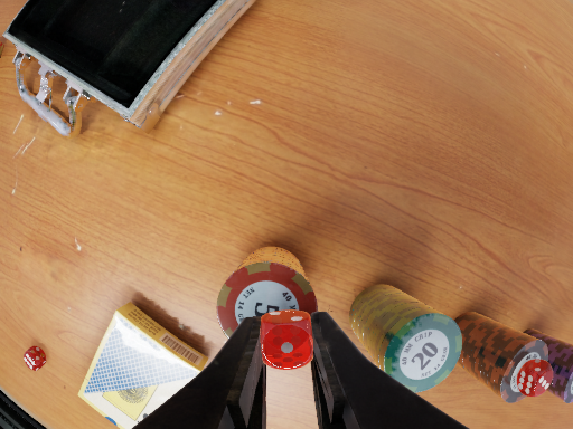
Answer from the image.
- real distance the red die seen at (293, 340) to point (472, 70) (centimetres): 23.4
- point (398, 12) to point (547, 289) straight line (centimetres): 26.3
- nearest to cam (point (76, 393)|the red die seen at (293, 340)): red die seen at (293, 340)
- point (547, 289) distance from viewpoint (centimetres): 18.1
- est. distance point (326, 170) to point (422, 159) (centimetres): 6.7
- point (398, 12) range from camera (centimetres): 18.5
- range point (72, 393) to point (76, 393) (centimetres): 0.6
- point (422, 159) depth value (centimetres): 18.2
